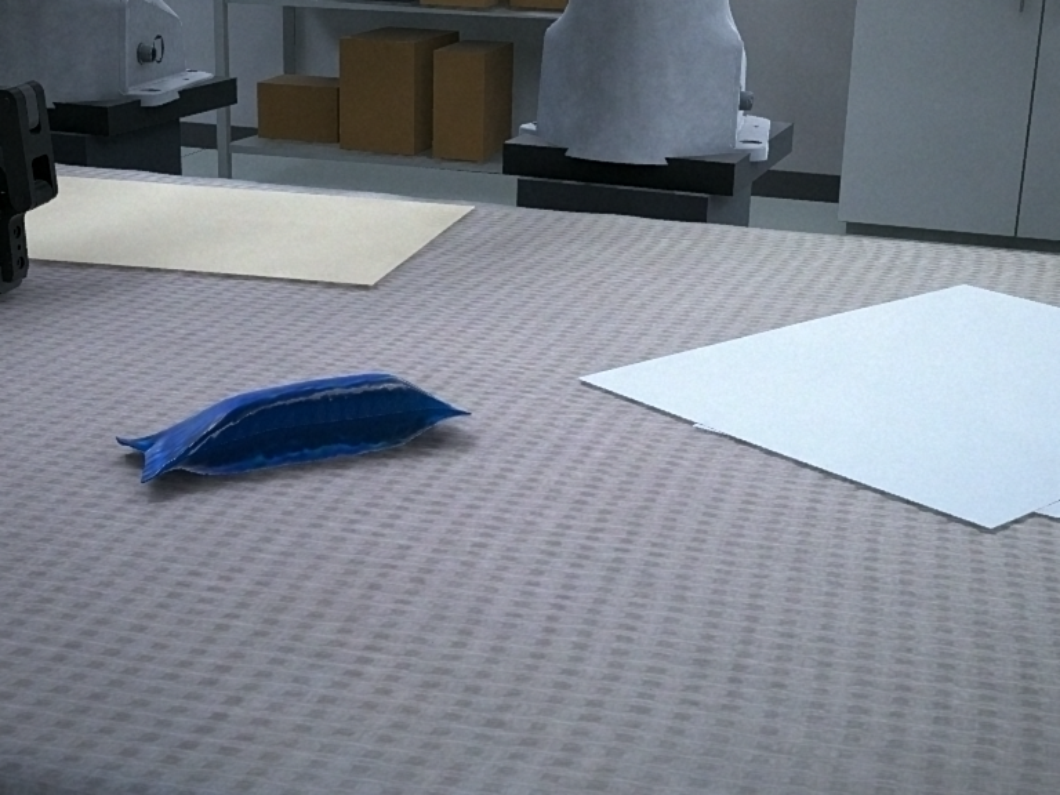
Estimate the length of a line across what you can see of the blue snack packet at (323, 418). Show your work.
True size: about 11.5 cm
Endpoints: (136, 449), (440, 400)
Size in the image = sqrt((440 - 136)^2 + (449 - 400)^2) = 308 px
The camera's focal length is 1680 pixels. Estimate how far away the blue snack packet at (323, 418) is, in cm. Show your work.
Depth = focal length * true size / size in the image = 1680 * 11.5 / 308 = 62.7 cm
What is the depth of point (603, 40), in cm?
116.3
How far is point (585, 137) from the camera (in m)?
1.179
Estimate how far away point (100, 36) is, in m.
1.330
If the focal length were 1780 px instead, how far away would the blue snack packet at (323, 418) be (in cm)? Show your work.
Depth = focal length * true size / size in the image = 1780 * 11.5 / 308 = 66.5 cm
